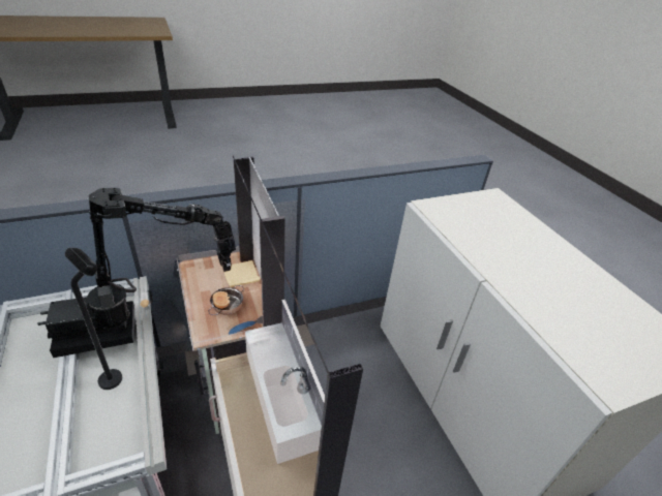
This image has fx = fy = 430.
Query: Which one is closer up, the pot at (229, 309) or point (425, 205)?
A: point (425, 205) B: the pot at (229, 309)
Result: B
Query: Answer this for the image: the yellow cloth at (245, 269) closer to the camera than point (9, 432)?
A: No B: Yes
Result: A
Query: What is the true 3D distance from point (9, 432) to the pot at (229, 309)?
A: 0.60 meters B: 0.93 meters
Result: A
Query: is point (253, 276) further away than 1 meter from cam
A: No B: Yes
Result: B
